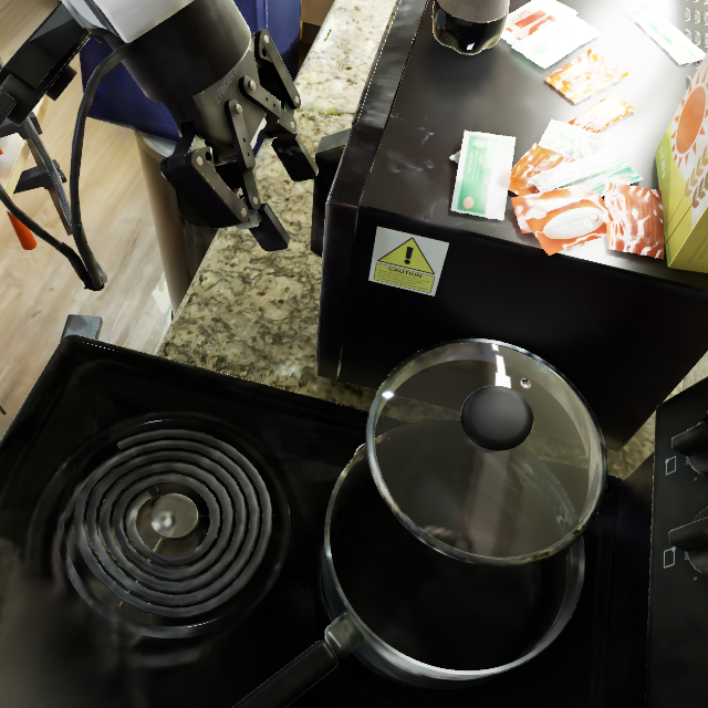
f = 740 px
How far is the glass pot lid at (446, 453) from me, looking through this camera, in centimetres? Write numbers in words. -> Fifty-nine centimetres.
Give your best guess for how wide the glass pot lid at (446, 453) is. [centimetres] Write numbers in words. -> Twenty centimetres.
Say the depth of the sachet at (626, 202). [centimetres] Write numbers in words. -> Sixty centimetres.
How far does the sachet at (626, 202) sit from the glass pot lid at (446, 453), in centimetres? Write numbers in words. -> Twenty-five centimetres.
